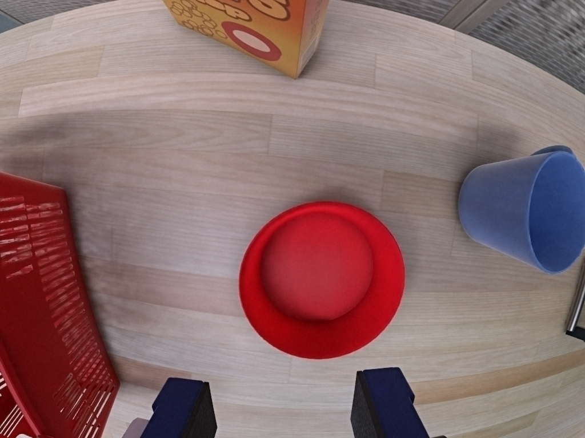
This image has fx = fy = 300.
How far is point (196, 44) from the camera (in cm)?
22.9
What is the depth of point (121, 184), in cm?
24.0
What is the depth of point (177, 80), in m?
0.232
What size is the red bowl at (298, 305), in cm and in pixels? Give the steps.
True span ≈ 12.3 cm
Edges: (238, 280), (405, 280)
Span in pixels = 405 - 238 = 167 px
